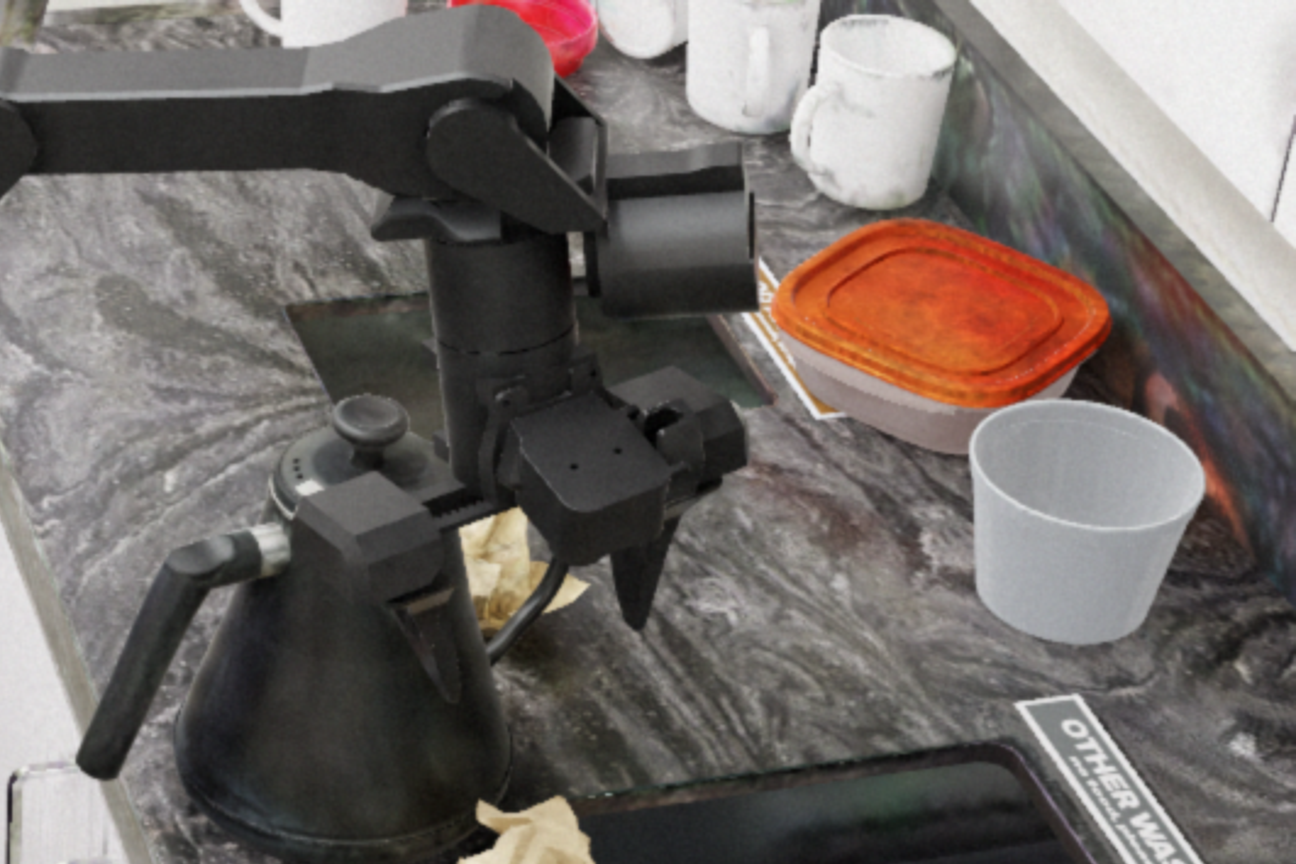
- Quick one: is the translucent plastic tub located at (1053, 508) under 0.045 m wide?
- No
